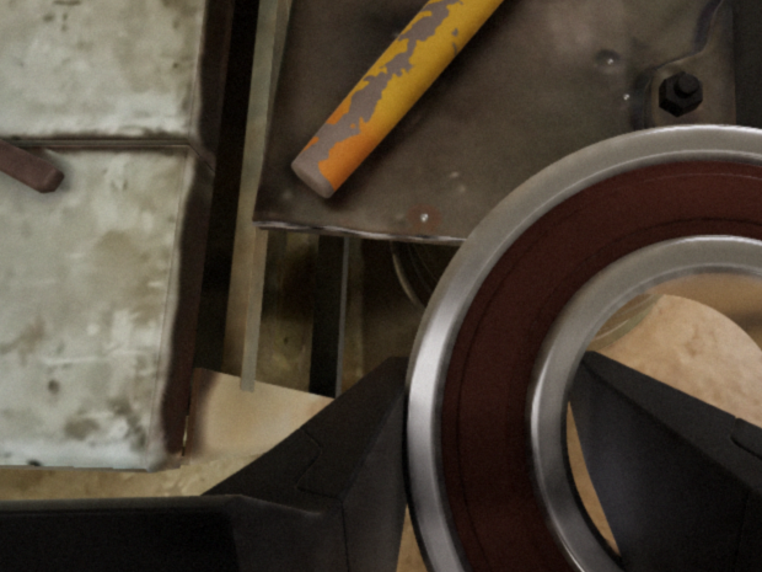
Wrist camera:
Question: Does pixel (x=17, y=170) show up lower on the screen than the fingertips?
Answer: no

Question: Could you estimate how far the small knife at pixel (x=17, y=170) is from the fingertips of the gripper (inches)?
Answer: ~13.6 inches

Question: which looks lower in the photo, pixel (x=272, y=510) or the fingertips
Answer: pixel (x=272, y=510)

